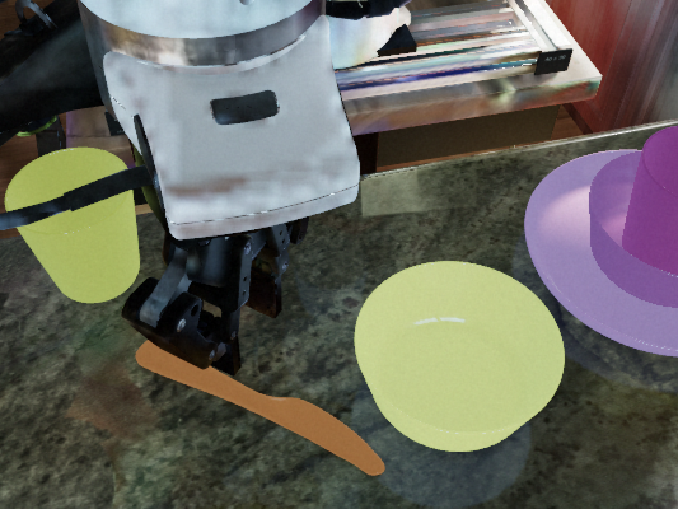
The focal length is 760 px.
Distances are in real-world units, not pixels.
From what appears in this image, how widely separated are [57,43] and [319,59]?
0.118m

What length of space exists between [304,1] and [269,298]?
21.7cm

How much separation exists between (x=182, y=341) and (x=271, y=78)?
5.39 inches

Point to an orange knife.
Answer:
(266, 406)

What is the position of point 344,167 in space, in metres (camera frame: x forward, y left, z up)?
(0.240, -0.002, 0.027)

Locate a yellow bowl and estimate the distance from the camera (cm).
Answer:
[444, 374], 47.8 cm

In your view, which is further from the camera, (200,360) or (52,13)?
(200,360)

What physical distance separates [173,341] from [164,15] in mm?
146

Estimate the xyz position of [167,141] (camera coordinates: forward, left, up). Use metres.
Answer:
(0.234, 0.053, 0.035)

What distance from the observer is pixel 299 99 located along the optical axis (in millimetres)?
246

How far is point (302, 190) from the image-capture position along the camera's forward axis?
0.778 ft

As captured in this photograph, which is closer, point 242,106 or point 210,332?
point 242,106

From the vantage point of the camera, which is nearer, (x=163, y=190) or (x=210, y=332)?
(x=163, y=190)

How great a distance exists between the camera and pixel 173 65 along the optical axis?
244 millimetres

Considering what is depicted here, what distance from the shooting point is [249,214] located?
0.776 ft

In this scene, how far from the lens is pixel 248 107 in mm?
241

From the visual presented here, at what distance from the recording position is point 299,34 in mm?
257

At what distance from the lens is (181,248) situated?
0.334 metres

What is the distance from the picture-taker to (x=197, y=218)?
23.2 cm
